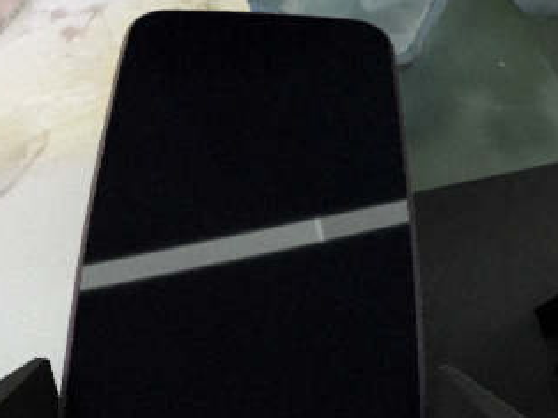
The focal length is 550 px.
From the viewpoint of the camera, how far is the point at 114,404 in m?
0.104

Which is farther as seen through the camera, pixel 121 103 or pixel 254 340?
pixel 121 103

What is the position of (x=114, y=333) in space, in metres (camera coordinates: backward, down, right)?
(-0.110, 0.026, -0.035)

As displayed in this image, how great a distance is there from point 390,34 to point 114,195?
968 mm

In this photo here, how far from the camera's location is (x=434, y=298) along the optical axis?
75.7 cm

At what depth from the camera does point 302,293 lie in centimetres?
11.7

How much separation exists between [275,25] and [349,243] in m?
0.068

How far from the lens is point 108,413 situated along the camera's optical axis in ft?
0.338

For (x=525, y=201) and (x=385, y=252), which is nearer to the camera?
(x=385, y=252)

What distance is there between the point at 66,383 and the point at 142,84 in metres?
0.078

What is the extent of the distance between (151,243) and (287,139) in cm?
4.2

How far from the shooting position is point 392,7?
101.7 cm

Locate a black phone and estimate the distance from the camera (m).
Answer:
(289, 215), 0.125 m

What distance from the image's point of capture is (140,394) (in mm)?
105

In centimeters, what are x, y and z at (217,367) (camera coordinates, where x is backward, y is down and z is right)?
(-10.9, 3.3, -1.3)

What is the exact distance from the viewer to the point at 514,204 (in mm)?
837

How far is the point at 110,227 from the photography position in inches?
4.75
